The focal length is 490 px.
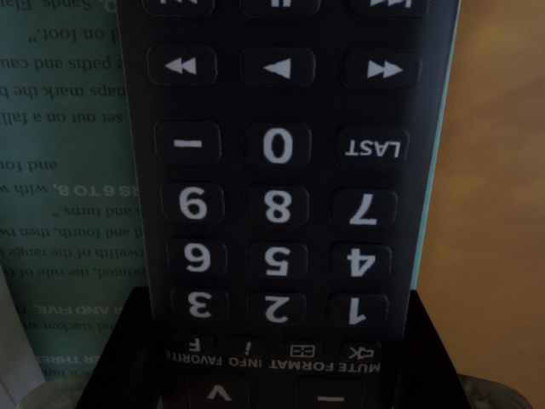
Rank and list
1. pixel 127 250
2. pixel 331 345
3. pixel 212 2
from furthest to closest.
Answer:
pixel 127 250 → pixel 331 345 → pixel 212 2

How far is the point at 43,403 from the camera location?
3.32 inches

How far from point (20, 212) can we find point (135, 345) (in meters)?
0.045

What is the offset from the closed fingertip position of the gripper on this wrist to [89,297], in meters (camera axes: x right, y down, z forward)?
(-0.047, -0.003, 0.002)

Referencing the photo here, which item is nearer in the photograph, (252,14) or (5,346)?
(252,14)

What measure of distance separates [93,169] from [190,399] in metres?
0.054

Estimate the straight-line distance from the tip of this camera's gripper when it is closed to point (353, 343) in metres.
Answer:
0.031

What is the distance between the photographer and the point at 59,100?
10.1cm

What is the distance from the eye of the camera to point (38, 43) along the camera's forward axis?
0.096 meters

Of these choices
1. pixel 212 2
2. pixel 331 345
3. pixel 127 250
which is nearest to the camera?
pixel 212 2

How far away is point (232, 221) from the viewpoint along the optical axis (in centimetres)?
8.4

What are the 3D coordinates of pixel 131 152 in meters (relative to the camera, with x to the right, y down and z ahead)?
(-0.031, -0.011, 0.106)

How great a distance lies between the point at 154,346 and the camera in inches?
3.98

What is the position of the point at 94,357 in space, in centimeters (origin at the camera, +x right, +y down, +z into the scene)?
(-4.8, 4.1, 13.0)

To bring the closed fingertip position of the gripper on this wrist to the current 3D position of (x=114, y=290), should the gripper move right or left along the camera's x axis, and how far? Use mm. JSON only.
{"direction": "left", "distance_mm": 40}

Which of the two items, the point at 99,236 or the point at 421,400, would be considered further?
the point at 99,236

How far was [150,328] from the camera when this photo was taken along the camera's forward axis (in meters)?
0.099

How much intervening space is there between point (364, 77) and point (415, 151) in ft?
0.050

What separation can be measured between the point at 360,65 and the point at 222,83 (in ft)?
0.068

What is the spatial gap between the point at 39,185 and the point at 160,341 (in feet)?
0.147

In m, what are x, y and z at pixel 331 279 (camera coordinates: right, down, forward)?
(0.011, 0.013, 0.088)

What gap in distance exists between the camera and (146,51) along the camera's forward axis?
7.4 centimetres

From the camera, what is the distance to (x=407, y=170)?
79mm

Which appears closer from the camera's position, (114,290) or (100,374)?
(100,374)

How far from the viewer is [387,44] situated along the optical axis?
7.1 centimetres

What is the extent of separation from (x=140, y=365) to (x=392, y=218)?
54mm
